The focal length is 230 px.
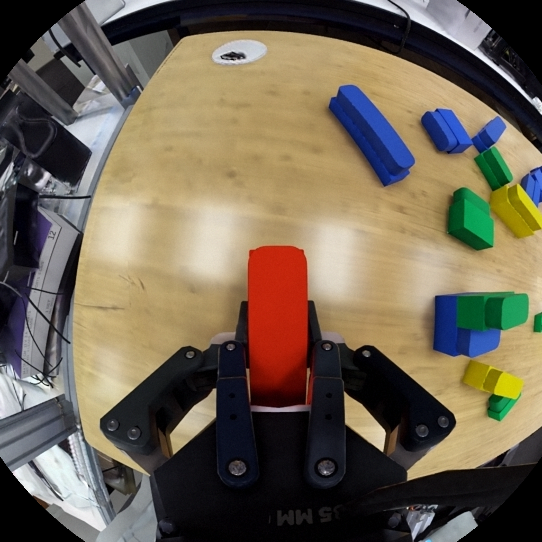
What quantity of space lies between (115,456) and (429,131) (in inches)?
25.60

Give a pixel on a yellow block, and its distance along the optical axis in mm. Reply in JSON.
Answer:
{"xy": [515, 218], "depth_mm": 188}

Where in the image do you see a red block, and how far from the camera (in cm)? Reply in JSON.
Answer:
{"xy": [271, 352], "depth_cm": 10.3}

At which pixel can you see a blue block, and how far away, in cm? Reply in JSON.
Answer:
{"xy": [449, 344], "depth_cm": 17.6}

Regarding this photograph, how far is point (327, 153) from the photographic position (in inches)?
8.81

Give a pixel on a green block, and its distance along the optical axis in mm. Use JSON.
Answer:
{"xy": [492, 310], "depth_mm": 123}

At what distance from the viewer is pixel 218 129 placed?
22.9cm

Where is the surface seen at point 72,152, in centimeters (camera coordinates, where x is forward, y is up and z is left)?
(25.1, 21.1, 35.2)

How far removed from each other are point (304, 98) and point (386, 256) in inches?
8.77

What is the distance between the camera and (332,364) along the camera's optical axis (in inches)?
3.43

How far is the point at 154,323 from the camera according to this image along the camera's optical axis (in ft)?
0.693

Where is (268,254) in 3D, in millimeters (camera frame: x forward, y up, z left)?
(106, 8, 1)

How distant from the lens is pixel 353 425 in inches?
7.82

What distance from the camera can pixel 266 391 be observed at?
0.331ft

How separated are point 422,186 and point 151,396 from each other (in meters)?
0.314

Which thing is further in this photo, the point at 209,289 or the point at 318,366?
the point at 209,289

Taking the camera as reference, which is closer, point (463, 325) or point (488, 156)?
point (463, 325)

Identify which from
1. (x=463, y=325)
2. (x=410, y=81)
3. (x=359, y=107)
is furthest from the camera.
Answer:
(x=410, y=81)

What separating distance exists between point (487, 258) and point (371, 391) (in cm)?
28.5

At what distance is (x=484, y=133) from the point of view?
194mm

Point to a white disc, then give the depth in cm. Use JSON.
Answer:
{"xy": [241, 50], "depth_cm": 24.2}

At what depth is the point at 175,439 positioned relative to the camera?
199mm
